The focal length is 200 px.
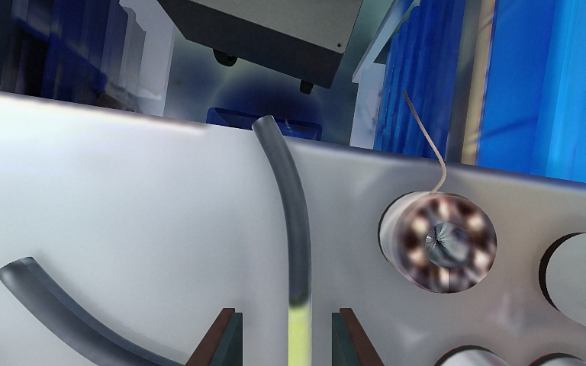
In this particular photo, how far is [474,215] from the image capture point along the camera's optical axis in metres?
0.07

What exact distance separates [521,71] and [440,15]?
450mm

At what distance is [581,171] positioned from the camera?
0.22 metres

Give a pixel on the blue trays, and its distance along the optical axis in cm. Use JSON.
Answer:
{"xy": [88, 92], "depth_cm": 60.1}

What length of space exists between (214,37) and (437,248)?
0.81m

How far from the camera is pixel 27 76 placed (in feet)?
1.52

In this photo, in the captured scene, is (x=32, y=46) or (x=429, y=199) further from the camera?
(x=32, y=46)

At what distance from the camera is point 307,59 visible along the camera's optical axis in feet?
1.90

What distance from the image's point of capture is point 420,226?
6.6 cm

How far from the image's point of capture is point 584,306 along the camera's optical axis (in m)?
0.07

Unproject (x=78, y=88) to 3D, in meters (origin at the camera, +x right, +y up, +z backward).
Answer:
(-0.612, 0.271, -0.557)

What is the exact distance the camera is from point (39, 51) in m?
0.48

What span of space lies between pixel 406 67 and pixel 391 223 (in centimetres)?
71.0

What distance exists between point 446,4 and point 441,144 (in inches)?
12.18

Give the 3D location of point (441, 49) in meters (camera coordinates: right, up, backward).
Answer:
(0.330, 0.296, -0.434)

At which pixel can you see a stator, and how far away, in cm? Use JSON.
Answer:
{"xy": [433, 248], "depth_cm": 7.2}

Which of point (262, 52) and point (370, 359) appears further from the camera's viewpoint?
point (262, 52)

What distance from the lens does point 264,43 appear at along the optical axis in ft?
1.88

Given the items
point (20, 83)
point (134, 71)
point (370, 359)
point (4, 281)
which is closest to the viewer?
point (370, 359)
